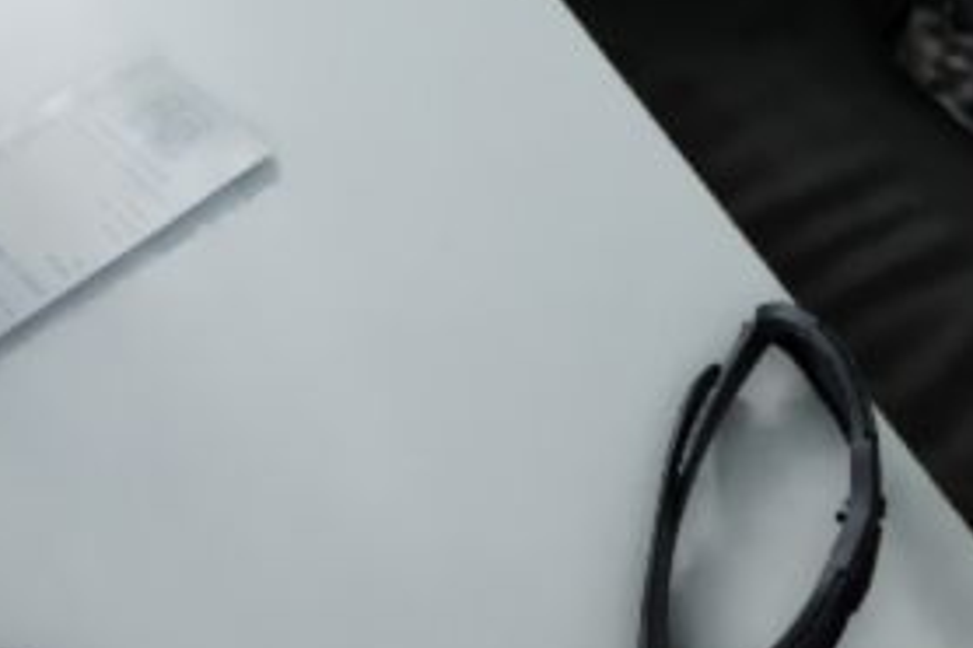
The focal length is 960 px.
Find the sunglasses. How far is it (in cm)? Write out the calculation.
Position in the image: (855, 537)
Endpoints: (654, 516), (878, 554)
Apparent span = sqrt((878 - 654)^2 + (554 - 516)^2) = 227 px
Physical span ≈ 6.1 cm
Depth = focal length * physical span / apparent span = 960 * 6.1 / 227 = 25.8 cm
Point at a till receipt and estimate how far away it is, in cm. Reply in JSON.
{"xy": [54, 166], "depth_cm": 35.7}
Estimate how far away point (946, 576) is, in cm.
27.9
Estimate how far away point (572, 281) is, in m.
0.334
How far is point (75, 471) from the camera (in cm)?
29.4
